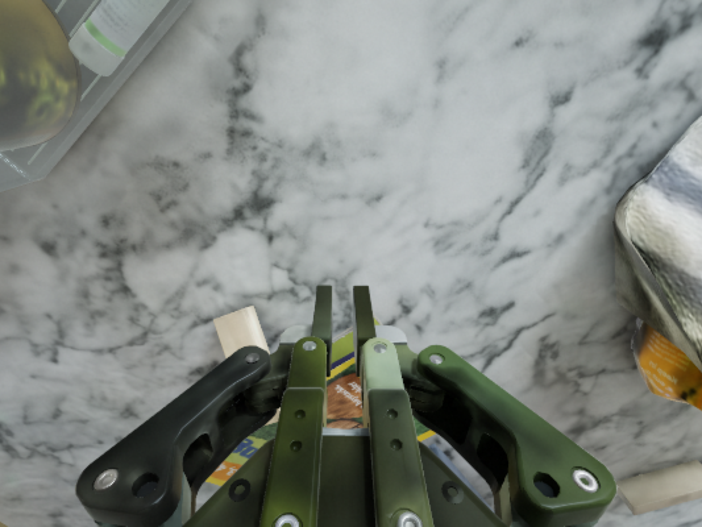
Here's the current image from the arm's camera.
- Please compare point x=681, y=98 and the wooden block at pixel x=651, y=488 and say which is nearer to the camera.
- Point x=681, y=98.
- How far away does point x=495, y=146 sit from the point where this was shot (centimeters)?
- 21.4 centimeters.
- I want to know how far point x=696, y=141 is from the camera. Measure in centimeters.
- 21.5 centimeters.
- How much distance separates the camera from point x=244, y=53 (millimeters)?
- 184 millimeters.
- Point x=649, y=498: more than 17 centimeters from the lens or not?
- Yep.
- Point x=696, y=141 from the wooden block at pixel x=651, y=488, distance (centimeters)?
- 32.2 centimeters.
